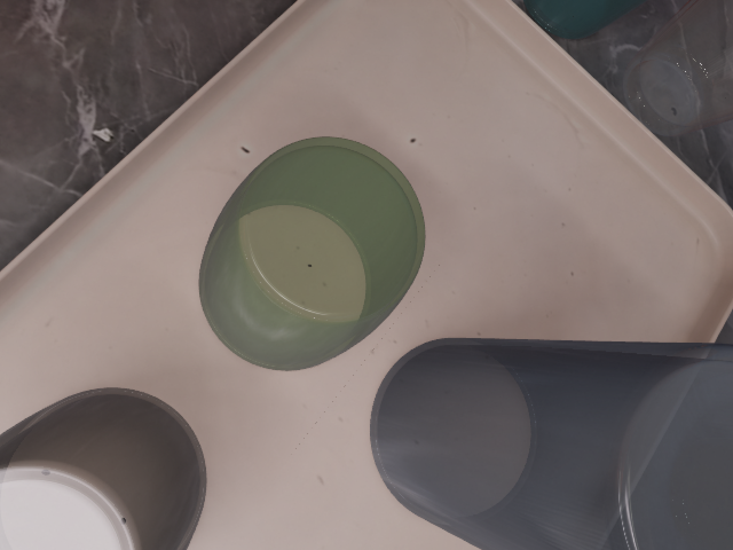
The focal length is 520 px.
What's the extra depth of the spot at (376,114) beyond the green glass at (301,248) in metres? No need to be exact. Just the number.
Answer: 0.12
Who's farther from the camera here, the spot at (284,399) or the spot at (506,283)?
Answer: spot at (506,283)
What's the depth to the spot at (293,542) in metres? No need to be exact. Just the number.
Answer: 0.22
the camera and the spot at (205,4) less than 0.6 m apart? Reply YES or NO.
Answer: YES
